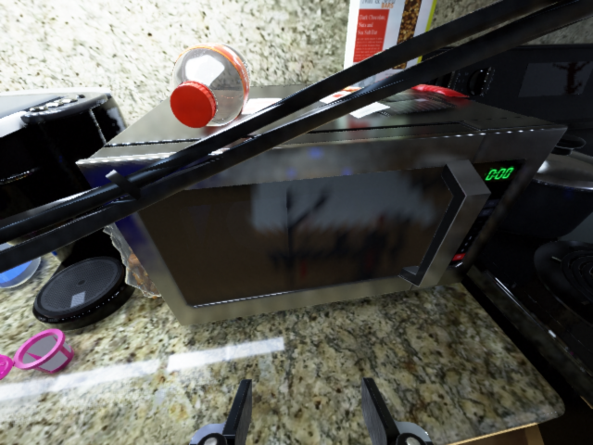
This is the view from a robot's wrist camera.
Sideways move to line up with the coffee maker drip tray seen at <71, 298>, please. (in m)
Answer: left by 0.368
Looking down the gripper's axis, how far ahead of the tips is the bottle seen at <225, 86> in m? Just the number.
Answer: 0.068
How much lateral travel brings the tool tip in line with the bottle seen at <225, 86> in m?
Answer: left by 0.069
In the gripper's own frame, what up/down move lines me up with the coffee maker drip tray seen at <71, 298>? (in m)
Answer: down by 0.025
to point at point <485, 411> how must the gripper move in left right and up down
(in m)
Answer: right by 0.228, down by 0.136
